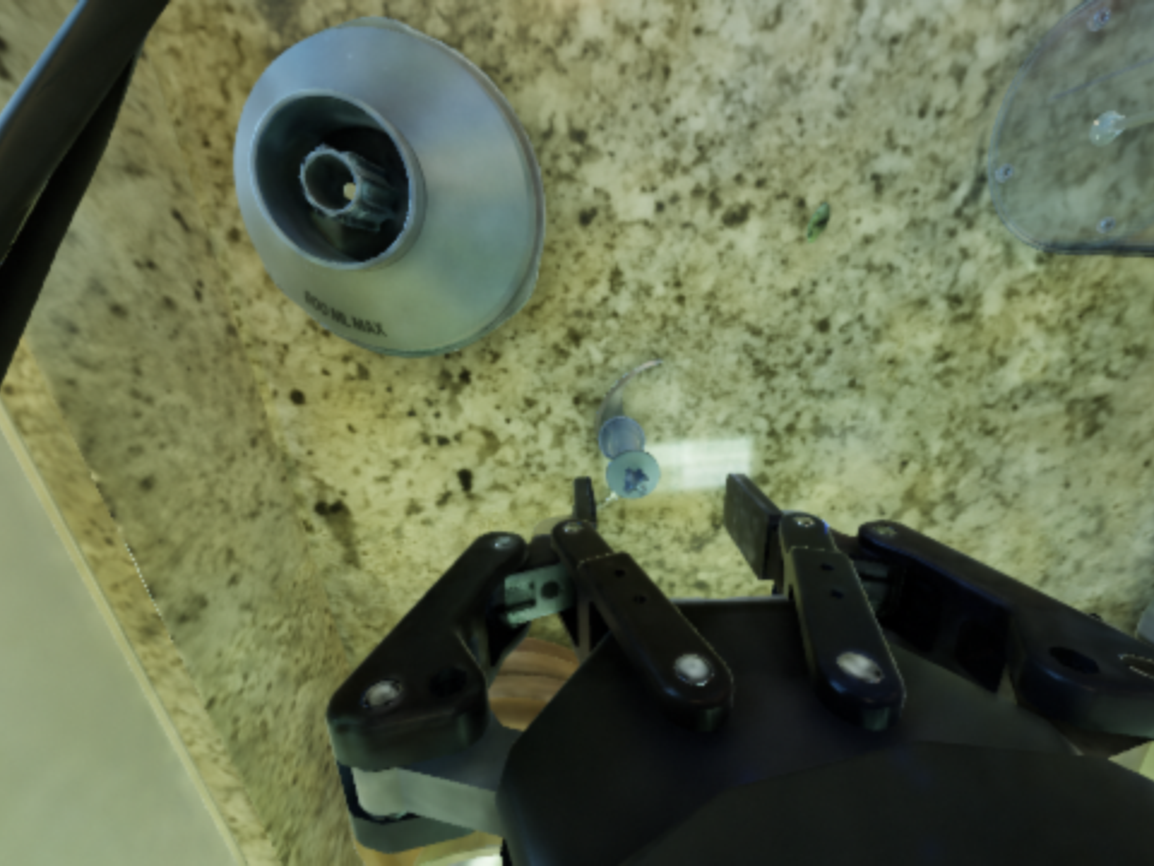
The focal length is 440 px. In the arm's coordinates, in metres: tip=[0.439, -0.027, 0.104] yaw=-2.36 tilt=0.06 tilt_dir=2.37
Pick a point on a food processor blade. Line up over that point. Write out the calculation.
Food processor blade: at (623, 458)
Spot straight below the gripper: (627, 418)
Gap right in the picture ≈ -0.006 m
Gap up in the picture ≈ -0.005 m
Picture right, in the arm's axes = (cos(yaw), sin(yaw)) = (cos(-2.36), sin(-2.36)) = (-0.710, -0.704)
Picture up, in the arm's axes = (-sin(yaw), cos(yaw)) = (0.704, -0.710)
Move = gap right × picture right + gap up × picture up = -0.006 × (-0.710, -0.704) + (-0.005) × (0.704, -0.710) = (0.001, 0.008) m
Target = tip + move = (0.439, -0.027) + (0.001, 0.008) = (0.440, -0.019) m
Length of the move = √(0.001² + 0.008²) = 0.008 m
Lined up before the move (within 0.02 m)? 0.008 < 0.02, so yes
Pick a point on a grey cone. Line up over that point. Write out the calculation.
Grey cone: at (383, 244)
Spot straight below the gripper: (627, 418)
Gap right in the picture ≈ -0.108 m
Gap up in the picture ≈ 0.093 m
Picture right, in the arm's axes = (cos(yaw), sin(yaw)) = (cos(-2.36), sin(-2.36)) = (-0.710, -0.704)
Picture up, in the arm's axes = (-sin(yaw), cos(yaw)) = (0.704, -0.710)
Move = gap right × picture right + gap up × picture up = -0.108 × (-0.710, -0.704) + 0.093 × (0.704, -0.710) = (0.142, 0.010) m
Target = tip + move = (0.439, -0.027) + (0.142, 0.010) = (0.581, -0.017) m
Length of the move = √(0.142² + 0.010²) = 0.142 m
Lined up before the move (within 0.02 m)? 0.142 ≥ 0.02, so no
